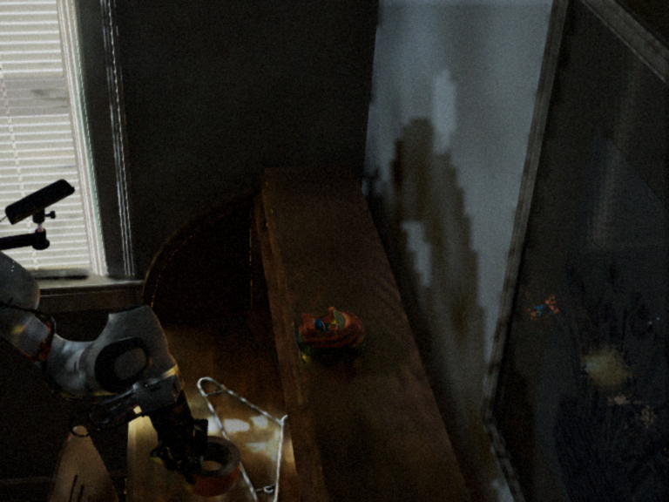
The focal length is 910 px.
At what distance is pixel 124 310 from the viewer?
1.605 metres

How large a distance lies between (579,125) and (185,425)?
3.325 ft

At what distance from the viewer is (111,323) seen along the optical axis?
62.85 inches

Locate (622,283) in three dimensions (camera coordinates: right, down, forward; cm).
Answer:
(28.2, 3.2, 88.9)

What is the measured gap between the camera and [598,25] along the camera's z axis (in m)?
0.907

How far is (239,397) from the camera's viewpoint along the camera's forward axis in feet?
6.906

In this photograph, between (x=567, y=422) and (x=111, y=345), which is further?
(x=111, y=345)

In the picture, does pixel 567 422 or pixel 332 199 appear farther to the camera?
pixel 332 199

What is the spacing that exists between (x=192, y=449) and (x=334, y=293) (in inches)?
15.67

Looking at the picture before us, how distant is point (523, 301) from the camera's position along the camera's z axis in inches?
46.18

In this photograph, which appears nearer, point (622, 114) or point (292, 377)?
point (622, 114)

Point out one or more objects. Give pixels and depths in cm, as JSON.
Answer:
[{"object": "white clothes hanger", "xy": [278, 464], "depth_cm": 194.7}, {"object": "orange toy car", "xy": [311, 329], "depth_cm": 158.1}]

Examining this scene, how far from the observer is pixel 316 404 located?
4.983ft

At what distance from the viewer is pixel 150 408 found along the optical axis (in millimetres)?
1585

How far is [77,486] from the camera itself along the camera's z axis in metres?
1.919

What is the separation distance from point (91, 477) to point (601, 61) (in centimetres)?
150.4

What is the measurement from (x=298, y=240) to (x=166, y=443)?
0.510m

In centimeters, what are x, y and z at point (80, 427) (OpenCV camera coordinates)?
(-54.9, 38.1, 196.2)
